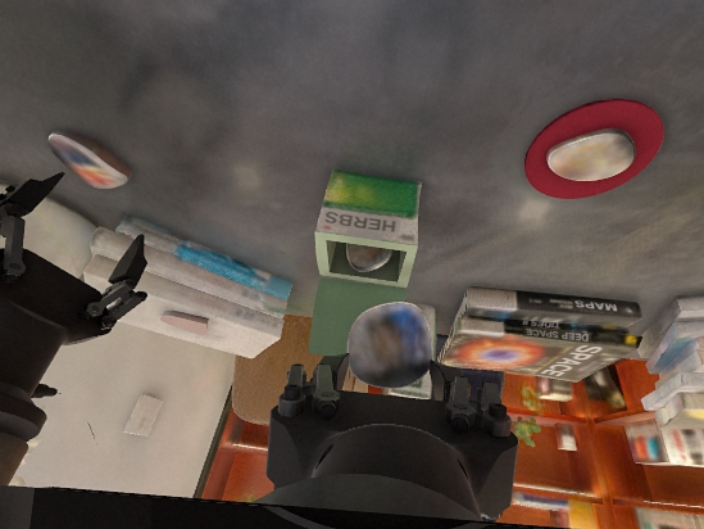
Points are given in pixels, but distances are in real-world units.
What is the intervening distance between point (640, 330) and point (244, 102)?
0.582m

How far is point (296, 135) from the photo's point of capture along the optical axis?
272 mm

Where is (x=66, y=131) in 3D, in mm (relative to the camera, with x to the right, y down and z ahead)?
(-255, -118, 314)

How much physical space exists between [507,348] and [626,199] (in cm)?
25.8

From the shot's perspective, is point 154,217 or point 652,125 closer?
point 652,125

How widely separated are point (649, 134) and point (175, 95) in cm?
34.8

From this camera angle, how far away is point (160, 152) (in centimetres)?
31.4

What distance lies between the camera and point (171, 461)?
0.943 metres

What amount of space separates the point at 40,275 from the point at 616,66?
398 mm

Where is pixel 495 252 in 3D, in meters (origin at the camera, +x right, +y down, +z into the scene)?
(0.163, -0.013, 0.349)

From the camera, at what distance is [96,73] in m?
0.261

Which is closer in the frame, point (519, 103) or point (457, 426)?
point (457, 426)

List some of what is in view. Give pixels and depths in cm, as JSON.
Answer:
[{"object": "blue book", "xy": [249, 276], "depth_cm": 45.1}, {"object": "red round coaster", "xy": [636, 116], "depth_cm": 20.5}, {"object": "blurry multicoloured disc", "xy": [395, 349], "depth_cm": 22.9}]

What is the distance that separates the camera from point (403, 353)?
0.228m

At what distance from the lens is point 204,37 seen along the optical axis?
224 millimetres

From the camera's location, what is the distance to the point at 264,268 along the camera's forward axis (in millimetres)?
464

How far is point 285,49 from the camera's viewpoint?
0.220 metres

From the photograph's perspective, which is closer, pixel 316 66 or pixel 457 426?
pixel 457 426
